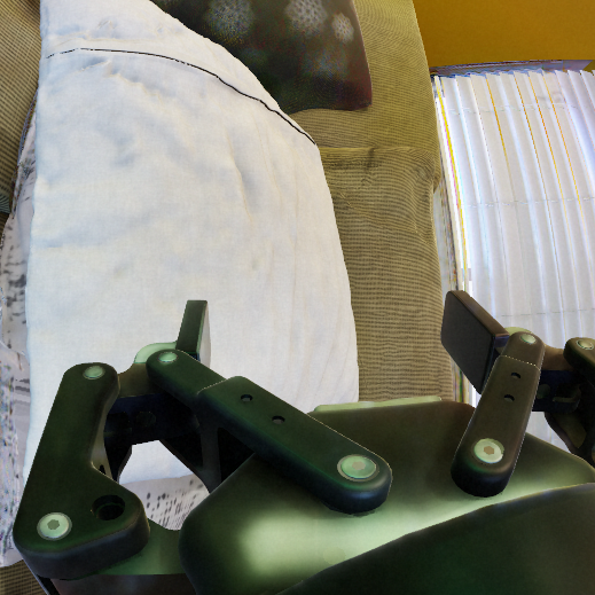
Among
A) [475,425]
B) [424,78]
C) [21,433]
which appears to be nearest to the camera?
[475,425]

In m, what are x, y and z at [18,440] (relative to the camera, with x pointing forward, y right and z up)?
(0.342, -0.248, -0.133)

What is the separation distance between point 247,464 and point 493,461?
4.5 centimetres

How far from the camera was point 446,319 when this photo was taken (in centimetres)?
16.3

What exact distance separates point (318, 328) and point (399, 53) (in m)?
0.665

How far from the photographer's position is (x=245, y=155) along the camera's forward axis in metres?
0.345

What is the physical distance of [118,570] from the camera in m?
0.062

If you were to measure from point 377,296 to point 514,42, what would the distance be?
108.9cm

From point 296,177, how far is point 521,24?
126.2 cm

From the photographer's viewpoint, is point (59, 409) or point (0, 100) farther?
point (0, 100)

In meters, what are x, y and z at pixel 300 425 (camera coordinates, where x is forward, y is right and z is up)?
(0.082, 0.001, -0.024)

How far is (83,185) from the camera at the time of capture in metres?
0.261

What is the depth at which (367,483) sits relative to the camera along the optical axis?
0.068 m

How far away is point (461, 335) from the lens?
151 mm

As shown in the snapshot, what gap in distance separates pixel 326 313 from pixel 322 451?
363 millimetres

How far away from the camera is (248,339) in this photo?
1.099ft

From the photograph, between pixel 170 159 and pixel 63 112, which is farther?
pixel 170 159

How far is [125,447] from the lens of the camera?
0.361ft

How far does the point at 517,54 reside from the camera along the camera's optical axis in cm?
112.0

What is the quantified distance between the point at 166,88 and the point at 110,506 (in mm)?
301

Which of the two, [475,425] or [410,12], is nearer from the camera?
[475,425]

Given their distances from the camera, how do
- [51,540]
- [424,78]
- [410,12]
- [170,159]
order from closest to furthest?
1. [51,540]
2. [170,159]
3. [424,78]
4. [410,12]

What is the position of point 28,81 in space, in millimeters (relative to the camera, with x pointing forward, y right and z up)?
(385, -283, 232)
